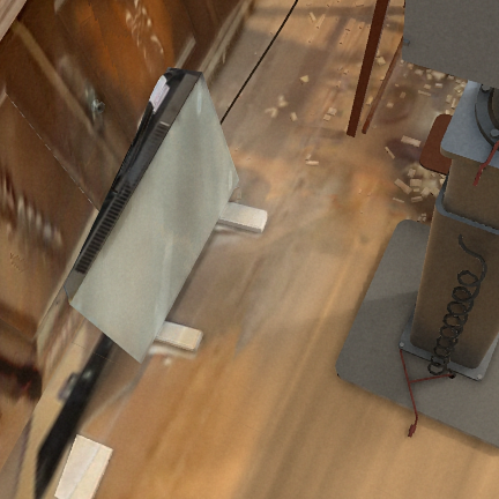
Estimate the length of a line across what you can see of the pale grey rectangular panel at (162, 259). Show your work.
True span ≈ 53.1 cm
Edge pixels: (122, 347), (221, 130)
Apparent span = √((221 - 122)² + (347 - 130)²) = 239 px
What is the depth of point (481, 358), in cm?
162.0
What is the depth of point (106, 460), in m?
1.818
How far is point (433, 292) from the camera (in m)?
1.368
